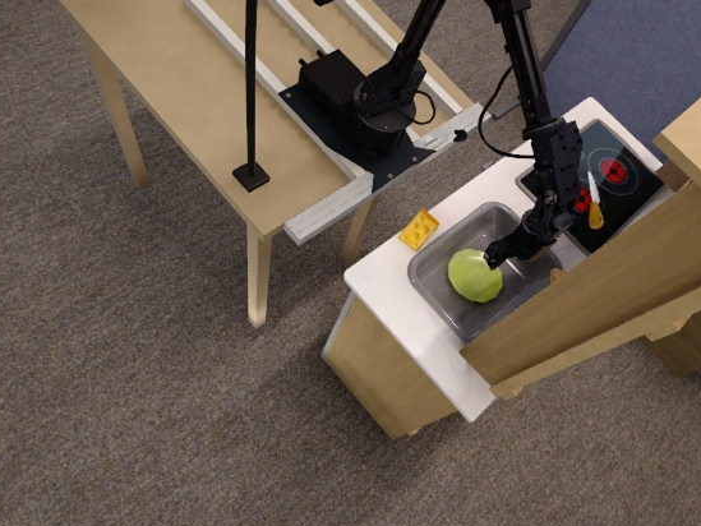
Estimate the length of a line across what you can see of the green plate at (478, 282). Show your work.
Actual size ≈ 10.0 cm
Edge pixels: (453, 255), (495, 297)
Size in the image = sqrt((495 - 453)^2 + (297 - 255)^2) = 59 px
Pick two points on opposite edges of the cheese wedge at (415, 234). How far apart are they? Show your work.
Actual size ≈ 5.8 cm
Edge pixels: (407, 245), (431, 215)
Size in the image = sqrt((431 - 407)^2 + (245 - 215)^2) = 38 px
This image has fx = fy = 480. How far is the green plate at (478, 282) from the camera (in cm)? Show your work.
Depth = focal length * actual size / size in the image = 480 * 10.0 / 59 = 81.4 cm
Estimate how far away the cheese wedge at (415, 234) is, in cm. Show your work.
Depth = focal length * actual size / size in the image = 480 * 5.8 / 38 = 73.3 cm
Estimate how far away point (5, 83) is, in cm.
131.0
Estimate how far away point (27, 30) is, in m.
1.388
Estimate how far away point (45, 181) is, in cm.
123.6
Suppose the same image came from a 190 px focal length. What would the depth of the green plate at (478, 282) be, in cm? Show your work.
Depth = focal length * actual size / size in the image = 190 * 10.0 / 59 = 32.2 cm
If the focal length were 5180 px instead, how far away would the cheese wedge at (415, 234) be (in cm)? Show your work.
Depth = focal length * actual size / size in the image = 5180 * 5.8 / 38 = 790.6 cm
